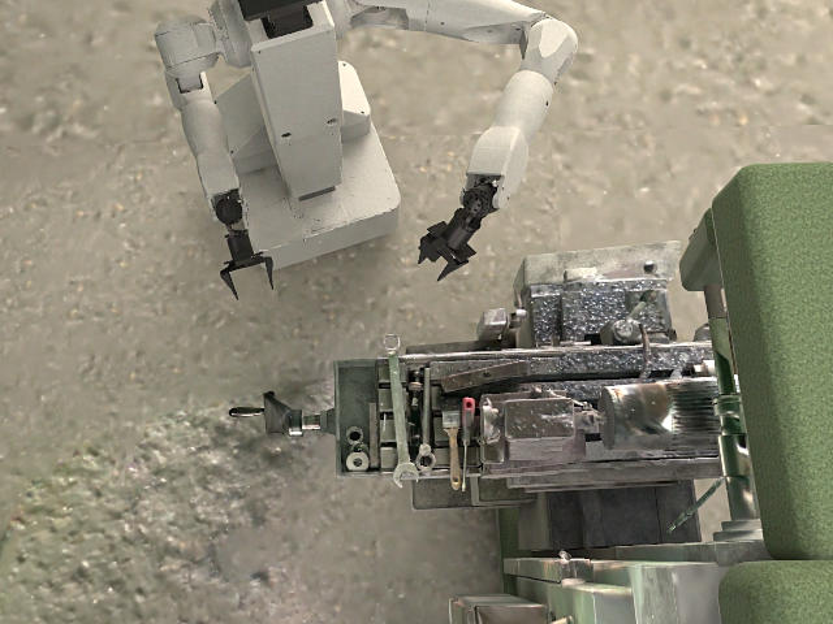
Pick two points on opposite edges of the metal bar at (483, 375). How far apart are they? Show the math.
Actual size ≈ 18.3 cm
Edges: (441, 385), (526, 366)
Size in the image = √((526 − 441)² + (385 − 366)²) = 87 px
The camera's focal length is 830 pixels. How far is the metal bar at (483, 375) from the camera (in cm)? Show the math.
Depth = focal length × actual size / size in the image = 830 × 18.3 / 87 = 174.6 cm
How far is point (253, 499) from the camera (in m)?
2.618
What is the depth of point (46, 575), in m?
2.535
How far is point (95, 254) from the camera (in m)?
2.827
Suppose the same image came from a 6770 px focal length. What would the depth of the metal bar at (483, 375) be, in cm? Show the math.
Depth = focal length × actual size / size in the image = 6770 × 18.3 / 87 = 1424.0 cm
